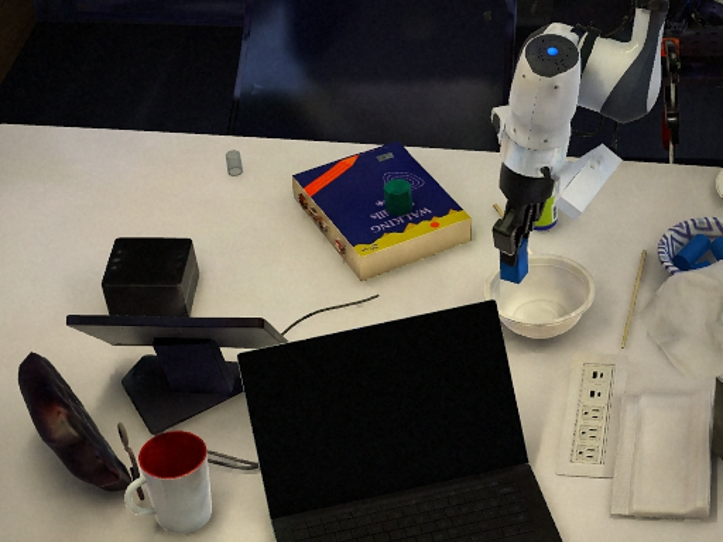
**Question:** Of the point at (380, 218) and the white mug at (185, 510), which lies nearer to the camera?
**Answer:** The white mug at (185, 510).

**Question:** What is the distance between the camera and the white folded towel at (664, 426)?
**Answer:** Approx. 2.69 metres.

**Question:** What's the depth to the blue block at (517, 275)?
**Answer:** Approx. 2.84 metres.

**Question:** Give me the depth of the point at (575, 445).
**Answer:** Approx. 2.69 metres.

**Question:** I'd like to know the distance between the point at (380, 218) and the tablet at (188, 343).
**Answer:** Approx. 0.43 metres.

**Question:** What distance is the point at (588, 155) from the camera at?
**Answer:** Approx. 2.72 metres.

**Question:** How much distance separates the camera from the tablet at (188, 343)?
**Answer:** Approx. 2.75 metres.

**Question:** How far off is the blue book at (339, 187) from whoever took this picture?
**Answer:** Approx. 3.11 metres.

